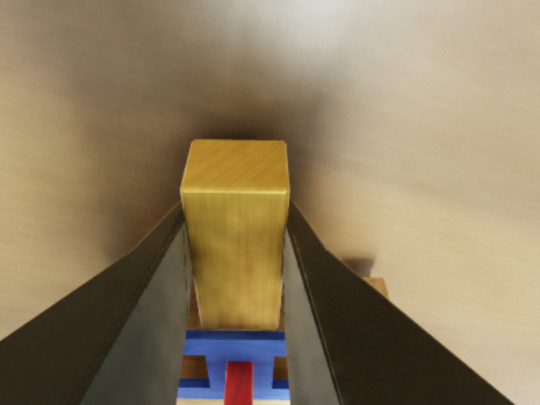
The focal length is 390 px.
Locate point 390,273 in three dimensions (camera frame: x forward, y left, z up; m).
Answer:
(0.140, -0.042, -0.024)

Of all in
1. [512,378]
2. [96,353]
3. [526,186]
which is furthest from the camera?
[512,378]

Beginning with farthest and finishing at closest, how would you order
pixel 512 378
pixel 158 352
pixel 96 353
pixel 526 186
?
pixel 512 378
pixel 526 186
pixel 158 352
pixel 96 353

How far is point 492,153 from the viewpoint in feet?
0.344

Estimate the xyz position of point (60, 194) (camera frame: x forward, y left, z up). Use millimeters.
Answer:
(113, 61, 2)

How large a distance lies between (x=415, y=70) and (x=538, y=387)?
195mm

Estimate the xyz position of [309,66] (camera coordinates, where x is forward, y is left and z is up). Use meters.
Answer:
(0.087, -0.009, 0.031)

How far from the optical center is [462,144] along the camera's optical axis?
10.3cm

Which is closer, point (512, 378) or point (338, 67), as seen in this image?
point (338, 67)

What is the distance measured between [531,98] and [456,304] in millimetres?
88

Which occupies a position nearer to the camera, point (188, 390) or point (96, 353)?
point (96, 353)

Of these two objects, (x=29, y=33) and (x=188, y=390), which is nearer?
(x=29, y=33)

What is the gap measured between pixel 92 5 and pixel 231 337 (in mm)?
88

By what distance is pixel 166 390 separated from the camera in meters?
0.077

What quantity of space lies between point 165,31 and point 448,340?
0.537 ft

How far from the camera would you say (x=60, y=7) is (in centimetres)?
7.7

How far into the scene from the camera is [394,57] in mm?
86

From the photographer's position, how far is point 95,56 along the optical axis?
0.085m

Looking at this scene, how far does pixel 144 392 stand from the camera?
64mm

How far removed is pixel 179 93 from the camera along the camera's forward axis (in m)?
0.091

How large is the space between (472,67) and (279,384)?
109 mm

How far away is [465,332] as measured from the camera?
0.168 metres

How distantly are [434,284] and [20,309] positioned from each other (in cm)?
15.8
